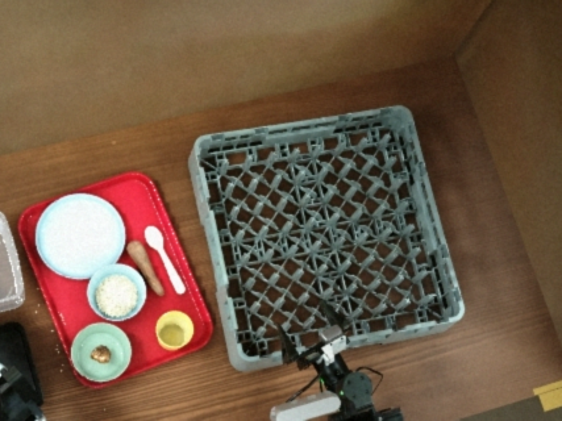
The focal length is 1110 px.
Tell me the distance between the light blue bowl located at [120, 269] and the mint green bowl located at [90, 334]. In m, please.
Approx. 0.15 metres
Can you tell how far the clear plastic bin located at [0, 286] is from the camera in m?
Approx. 2.28 metres
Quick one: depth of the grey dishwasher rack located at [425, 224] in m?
Approx. 2.44 metres
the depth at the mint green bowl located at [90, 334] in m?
Approx. 2.28 metres
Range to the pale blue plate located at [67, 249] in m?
Approx. 2.33 metres
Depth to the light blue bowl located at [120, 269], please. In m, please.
Approx. 2.31 metres
